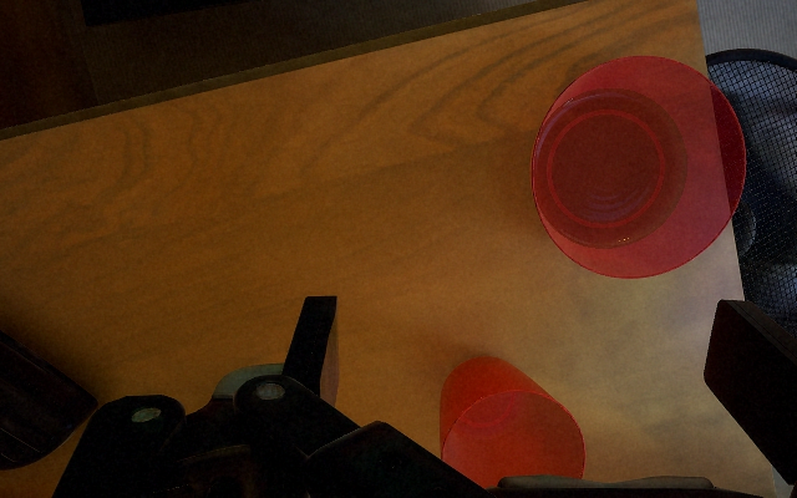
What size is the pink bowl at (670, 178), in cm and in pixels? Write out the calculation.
Real size ≈ 12.1 cm
Edge pixels: (638, 56), (638, 278)
Size in pixels = 278 - 56 = 222 px
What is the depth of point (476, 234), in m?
0.421
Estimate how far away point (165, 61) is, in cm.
111.6
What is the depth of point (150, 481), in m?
0.093
